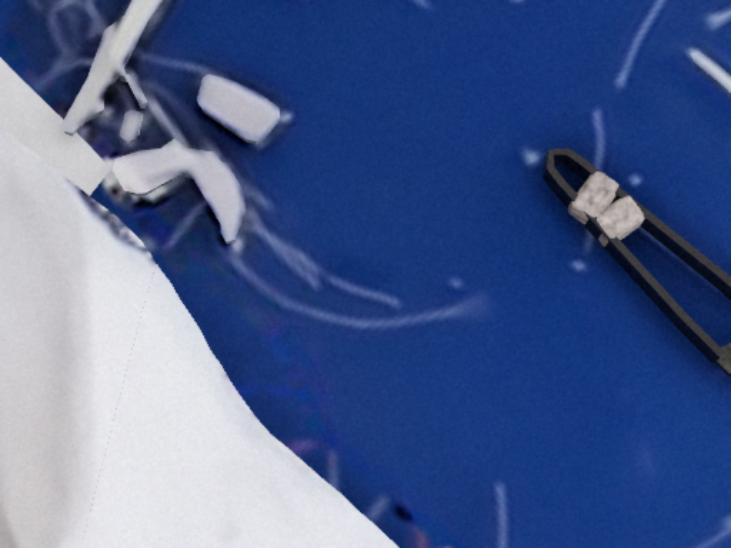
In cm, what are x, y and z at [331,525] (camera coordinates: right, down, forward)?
(-0.8, 6.3, 63.4)

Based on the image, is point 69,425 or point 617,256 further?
point 617,256

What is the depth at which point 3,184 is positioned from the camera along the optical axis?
2.018ft

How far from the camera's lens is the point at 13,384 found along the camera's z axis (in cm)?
60.7

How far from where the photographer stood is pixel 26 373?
1.997ft

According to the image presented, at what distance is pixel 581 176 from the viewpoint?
69.9cm

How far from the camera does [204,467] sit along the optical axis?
62.2 centimetres

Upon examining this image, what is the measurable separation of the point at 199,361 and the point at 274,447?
30 mm

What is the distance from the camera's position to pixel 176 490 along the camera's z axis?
619 mm

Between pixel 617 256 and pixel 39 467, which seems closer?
pixel 39 467

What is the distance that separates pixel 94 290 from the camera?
0.615m

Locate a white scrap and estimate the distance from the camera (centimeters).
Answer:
[116,47], 69.5 centimeters

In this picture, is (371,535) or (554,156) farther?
(554,156)

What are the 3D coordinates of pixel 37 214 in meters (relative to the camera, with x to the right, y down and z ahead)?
(-0.080, -0.014, 0.617)

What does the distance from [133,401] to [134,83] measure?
114 mm

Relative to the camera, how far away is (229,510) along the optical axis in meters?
0.624

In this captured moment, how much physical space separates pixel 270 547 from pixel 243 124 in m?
0.128

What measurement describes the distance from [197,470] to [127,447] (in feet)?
0.062
